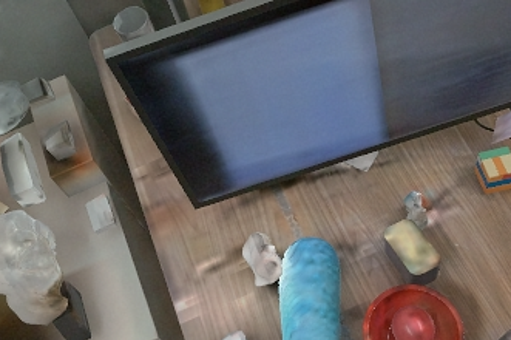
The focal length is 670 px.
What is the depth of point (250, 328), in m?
1.200
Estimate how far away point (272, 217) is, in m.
1.289
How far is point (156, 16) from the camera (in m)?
1.404
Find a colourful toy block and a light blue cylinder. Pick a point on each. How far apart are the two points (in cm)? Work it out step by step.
Colourful toy block: pixel (491, 170), depth ≈ 118.9 cm
Light blue cylinder: pixel (320, 311), depth ≈ 110.2 cm
Offset in the image plane ≈ 39.1 cm
Depth offset = 118.9 - 110.2 = 8.7 cm
Total distance = √(offset in the image plane² + depth offset²) = √(39.1² + 8.7²) = 40.1 cm
